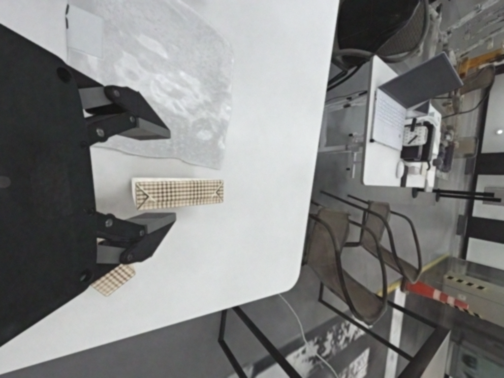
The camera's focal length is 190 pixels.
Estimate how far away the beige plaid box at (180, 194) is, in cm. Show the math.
True size ≈ 10.1 cm
Edges: (132, 194), (223, 194)
Size in the image = 223 − 132 = 91 px
Distance from the camera = focal length × true size ÷ size in the image = 190 × 10.1 ÷ 91 = 21.1 cm
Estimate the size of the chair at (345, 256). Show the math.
True size ≈ 64.9 cm
Edges: (308, 221), (387, 296)
Size in the image = √((387 − 308)² + (296 − 221)²) = 109 px
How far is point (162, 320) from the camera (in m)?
0.33
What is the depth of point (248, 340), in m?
1.49
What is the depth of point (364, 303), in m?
1.10
